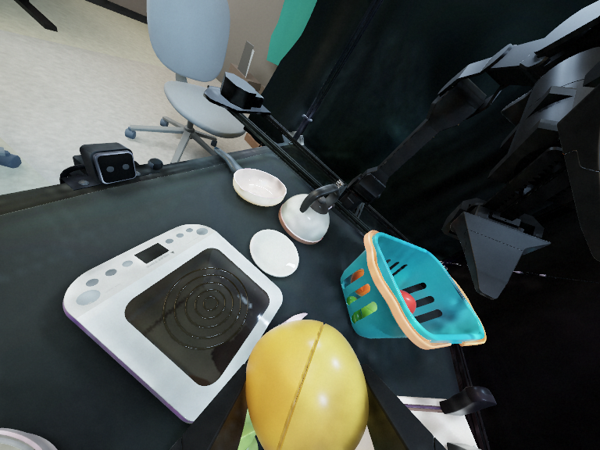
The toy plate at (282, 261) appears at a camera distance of 13.8 inches.
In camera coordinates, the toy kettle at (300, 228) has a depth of 15.4 inches.
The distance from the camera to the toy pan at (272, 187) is 17.9 inches.
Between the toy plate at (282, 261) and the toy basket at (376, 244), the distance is 6.6 inches.
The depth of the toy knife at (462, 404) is 6.5 inches.
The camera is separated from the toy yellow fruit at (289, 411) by 2.5 inches.
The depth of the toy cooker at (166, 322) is 7.3 inches.
